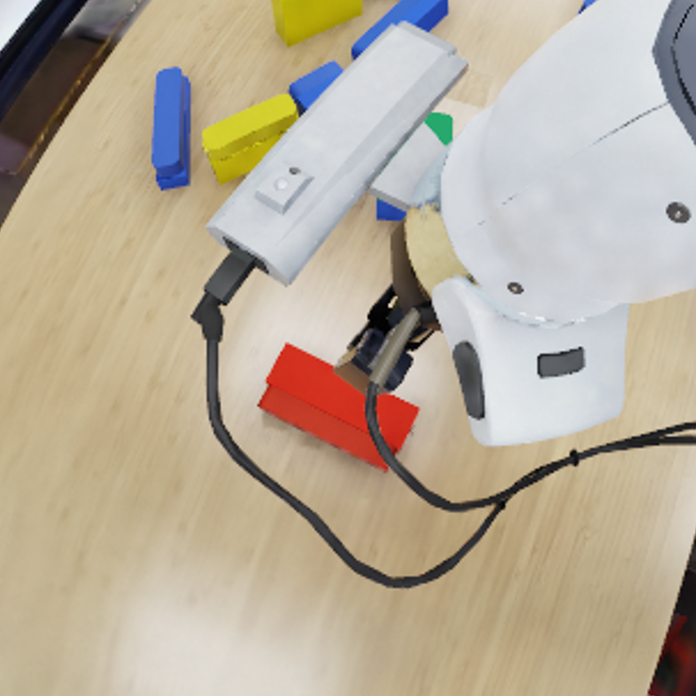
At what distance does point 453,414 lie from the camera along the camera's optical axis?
0.588 metres

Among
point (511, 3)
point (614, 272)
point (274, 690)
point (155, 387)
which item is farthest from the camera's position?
point (511, 3)

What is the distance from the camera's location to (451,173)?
225mm

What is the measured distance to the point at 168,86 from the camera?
0.655m

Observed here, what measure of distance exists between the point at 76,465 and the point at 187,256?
0.719 feet

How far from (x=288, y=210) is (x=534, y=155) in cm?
12.2

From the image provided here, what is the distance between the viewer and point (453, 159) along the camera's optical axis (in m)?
0.226

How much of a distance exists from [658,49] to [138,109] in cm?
67.6

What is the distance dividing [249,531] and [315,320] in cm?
19.5

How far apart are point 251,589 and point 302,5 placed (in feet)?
1.867

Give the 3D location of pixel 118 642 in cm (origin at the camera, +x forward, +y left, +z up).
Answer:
(54.7, 21.4, -25.2)

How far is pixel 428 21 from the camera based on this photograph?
2.263ft

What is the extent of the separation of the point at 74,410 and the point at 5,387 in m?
0.084

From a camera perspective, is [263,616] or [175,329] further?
[175,329]

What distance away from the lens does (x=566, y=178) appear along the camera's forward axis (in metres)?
0.155

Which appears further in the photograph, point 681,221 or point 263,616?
point 263,616

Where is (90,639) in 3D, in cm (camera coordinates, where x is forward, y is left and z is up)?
(54.8, 24.2, -25.2)

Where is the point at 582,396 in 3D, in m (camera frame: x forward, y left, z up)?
(0.257, -0.092, -0.019)

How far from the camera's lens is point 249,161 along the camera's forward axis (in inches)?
25.58

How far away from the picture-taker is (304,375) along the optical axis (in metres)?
0.572

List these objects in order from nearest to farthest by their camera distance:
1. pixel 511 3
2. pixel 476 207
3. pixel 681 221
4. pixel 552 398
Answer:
pixel 681 221 → pixel 476 207 → pixel 552 398 → pixel 511 3

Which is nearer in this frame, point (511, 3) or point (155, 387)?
point (155, 387)

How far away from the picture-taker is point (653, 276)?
0.162 metres
